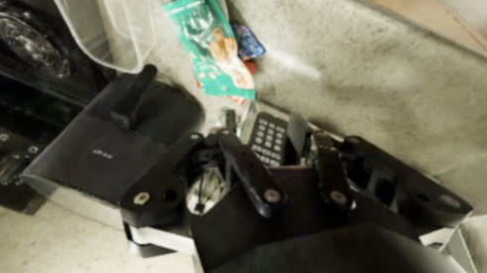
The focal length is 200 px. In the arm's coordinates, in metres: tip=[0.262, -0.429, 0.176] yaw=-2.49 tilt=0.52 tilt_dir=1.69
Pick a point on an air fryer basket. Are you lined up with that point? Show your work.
Air fryer basket: pixel (149, 99)
Where the gripper would land: (287, 15)
Offset right in the image ≈ -0.262 m
Offset up in the image ≈ -0.209 m
Image right, in the arm's axes = (cos(yaw), sin(yaw)) = (cos(-2.49), sin(-2.49)) = (-0.795, -0.606)
Image up, in the arm's axes = (-sin(yaw), cos(yaw)) = (0.606, -0.795)
Move = offset right * image right + offset up * image up = -0.262 * (-0.795, -0.606) + (-0.209) * (0.606, -0.795) = (0.082, 0.325) m
Target = tip + move = (0.262, -0.429) + (0.082, 0.325) = (0.344, -0.104) m
Length of the move = sqrt(0.082^2 + 0.325^2) = 0.335 m
Lined up (within 0.02 m)? 0.335 >= 0.02, so no
